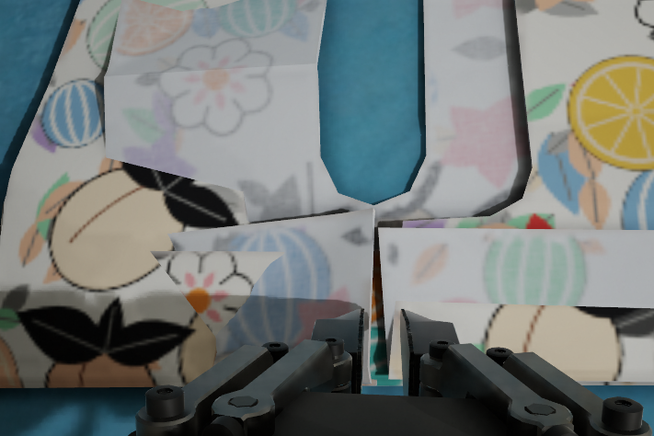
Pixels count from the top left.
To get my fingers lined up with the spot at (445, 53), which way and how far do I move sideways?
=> right by 26 millimeters
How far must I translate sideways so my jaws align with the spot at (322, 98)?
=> left by 25 millimeters
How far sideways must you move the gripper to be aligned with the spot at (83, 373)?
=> left by 111 millimeters
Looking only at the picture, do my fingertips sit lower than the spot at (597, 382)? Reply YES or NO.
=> NO
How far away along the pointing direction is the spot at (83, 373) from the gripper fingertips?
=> approx. 26 millimeters
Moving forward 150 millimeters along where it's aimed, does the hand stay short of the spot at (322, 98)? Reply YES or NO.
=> NO
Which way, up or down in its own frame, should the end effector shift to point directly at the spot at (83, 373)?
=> down
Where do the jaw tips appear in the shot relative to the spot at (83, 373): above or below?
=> above
